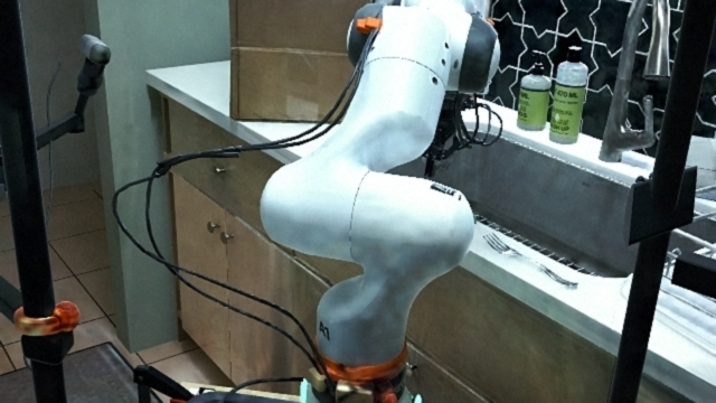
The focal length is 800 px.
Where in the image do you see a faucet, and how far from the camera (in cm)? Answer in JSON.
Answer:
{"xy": [613, 146], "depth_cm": 165.2}

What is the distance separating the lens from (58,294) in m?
2.88

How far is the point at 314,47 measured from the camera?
70.06 inches

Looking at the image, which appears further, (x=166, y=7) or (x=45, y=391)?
(x=166, y=7)

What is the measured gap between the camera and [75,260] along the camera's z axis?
313.1 cm

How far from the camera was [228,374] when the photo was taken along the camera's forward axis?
7.425ft

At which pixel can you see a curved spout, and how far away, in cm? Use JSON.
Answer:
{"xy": [657, 73], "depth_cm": 136.9}

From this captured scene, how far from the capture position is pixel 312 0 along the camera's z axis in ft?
5.66

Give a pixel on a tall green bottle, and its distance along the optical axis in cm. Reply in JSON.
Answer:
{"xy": [576, 85], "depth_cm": 171.3}

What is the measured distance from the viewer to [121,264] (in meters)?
2.43

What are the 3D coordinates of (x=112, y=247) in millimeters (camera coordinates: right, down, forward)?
(-759, 143, 2475)

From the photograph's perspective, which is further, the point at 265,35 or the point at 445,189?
the point at 265,35

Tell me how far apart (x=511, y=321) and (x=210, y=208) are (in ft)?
3.60

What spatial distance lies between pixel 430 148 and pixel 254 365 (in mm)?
823

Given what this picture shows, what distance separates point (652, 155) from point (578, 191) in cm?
17.6

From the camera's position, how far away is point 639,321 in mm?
702

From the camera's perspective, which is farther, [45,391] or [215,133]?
[215,133]

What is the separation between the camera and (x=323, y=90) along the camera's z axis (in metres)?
1.82

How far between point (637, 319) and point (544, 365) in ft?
1.72

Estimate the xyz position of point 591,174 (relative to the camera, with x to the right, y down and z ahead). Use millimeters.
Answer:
(488, -57, 1675)
